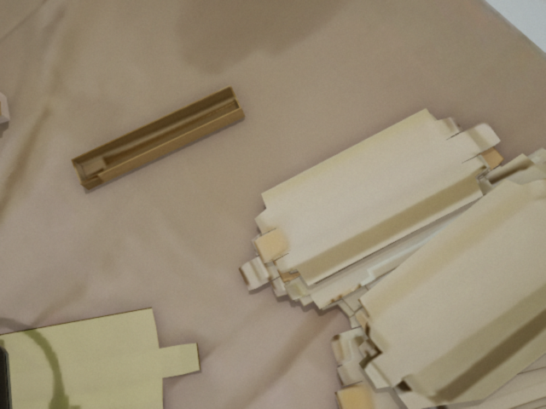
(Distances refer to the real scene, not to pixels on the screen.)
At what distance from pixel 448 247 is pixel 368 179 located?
7.3cm

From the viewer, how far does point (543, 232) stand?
0.424m

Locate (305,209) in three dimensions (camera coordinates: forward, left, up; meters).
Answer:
(0.455, -0.023, -0.003)

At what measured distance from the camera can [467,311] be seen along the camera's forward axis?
1.369 feet

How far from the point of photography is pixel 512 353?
0.399 meters

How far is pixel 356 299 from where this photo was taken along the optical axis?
17.29 inches

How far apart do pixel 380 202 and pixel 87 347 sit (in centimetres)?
23.3

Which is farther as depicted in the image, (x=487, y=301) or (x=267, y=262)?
(x=267, y=262)

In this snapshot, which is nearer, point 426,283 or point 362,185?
point 426,283

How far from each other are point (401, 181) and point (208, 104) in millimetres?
160

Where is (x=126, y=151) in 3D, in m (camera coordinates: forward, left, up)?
(0.499, 0.114, 0.042)

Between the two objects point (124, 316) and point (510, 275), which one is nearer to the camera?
point (510, 275)

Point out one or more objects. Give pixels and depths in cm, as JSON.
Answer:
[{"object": "folded tray", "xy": [176, 125], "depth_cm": 49.9}, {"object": "cardboard blank", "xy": [393, 204], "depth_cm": 44.2}]

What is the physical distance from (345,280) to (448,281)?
0.223 ft

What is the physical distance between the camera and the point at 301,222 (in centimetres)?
45.3

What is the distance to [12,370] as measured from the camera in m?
0.465

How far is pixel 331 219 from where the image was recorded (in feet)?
1.475

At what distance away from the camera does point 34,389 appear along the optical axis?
460 mm
